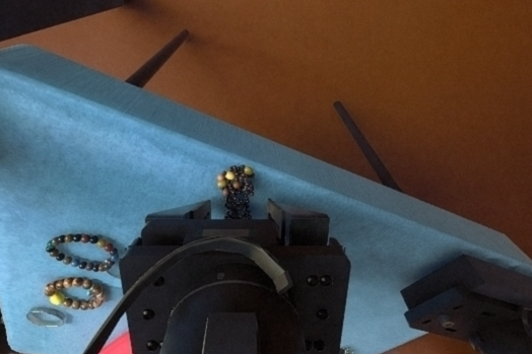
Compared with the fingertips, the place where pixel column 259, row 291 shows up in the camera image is lower.
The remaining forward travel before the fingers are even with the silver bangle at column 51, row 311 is 8.2 centimetres.
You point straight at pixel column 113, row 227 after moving 12.3 centimetres left and 3.6 centimetres down.
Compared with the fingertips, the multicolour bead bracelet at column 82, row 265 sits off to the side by 17.0 centimetres left.
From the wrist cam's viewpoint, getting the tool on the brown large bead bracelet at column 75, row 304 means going down.
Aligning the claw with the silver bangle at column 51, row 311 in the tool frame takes 26.2 centimetres left and 20.8 centimetres down.
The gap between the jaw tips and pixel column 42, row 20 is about 37.1 centimetres.
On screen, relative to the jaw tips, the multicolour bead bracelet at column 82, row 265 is lower.
